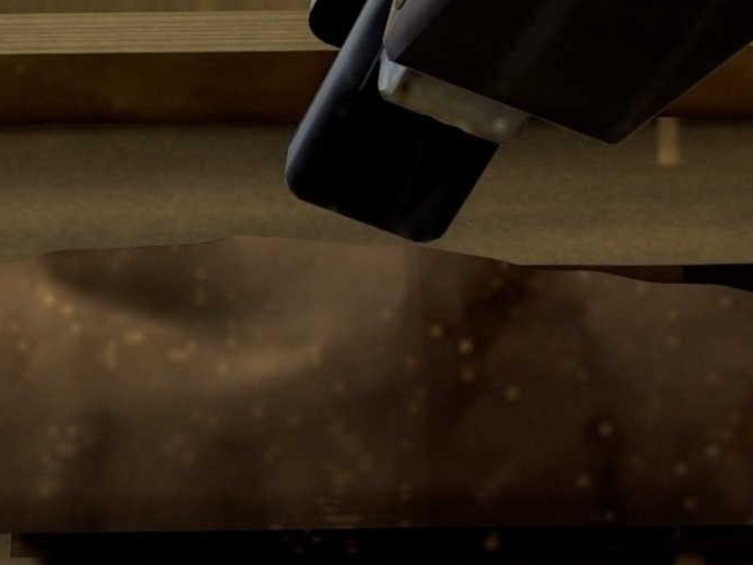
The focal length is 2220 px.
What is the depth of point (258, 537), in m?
0.295
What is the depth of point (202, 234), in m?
0.334
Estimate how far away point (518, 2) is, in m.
0.206
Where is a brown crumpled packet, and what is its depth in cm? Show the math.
Location: (561, 455)
Edges: (418, 245), (421, 551)
Span in pixels = sqrt((421 - 418)^2 + (551 - 245)^2) = 306 px
Actual span: about 4.1 cm
Distance = focal length * actual span / span in pixels = 2220 * 4.1 / 306 = 29.7 cm
